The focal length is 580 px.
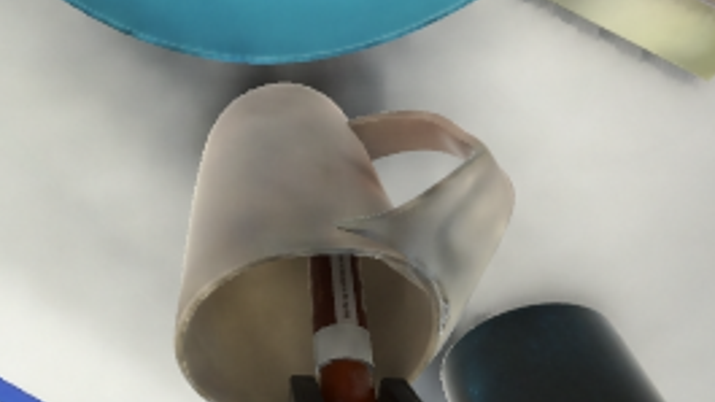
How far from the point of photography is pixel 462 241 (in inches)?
6.96

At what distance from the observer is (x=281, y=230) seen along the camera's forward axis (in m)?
0.156

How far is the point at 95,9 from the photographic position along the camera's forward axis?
13.6 centimetres

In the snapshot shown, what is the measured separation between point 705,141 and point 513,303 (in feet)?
0.351

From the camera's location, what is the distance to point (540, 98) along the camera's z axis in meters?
0.261

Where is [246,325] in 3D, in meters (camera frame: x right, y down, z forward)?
(-0.045, 0.047, 0.213)

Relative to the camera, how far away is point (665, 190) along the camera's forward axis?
11.95 inches

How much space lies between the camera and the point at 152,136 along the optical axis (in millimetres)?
231

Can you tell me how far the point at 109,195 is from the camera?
0.242m

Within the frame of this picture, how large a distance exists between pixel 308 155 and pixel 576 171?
0.145 metres

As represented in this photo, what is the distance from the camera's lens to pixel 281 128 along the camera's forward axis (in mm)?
197

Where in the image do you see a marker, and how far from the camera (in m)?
(346, 287), 0.180 m

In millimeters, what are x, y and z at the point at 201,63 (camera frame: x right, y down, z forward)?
(-62, -51, 219)
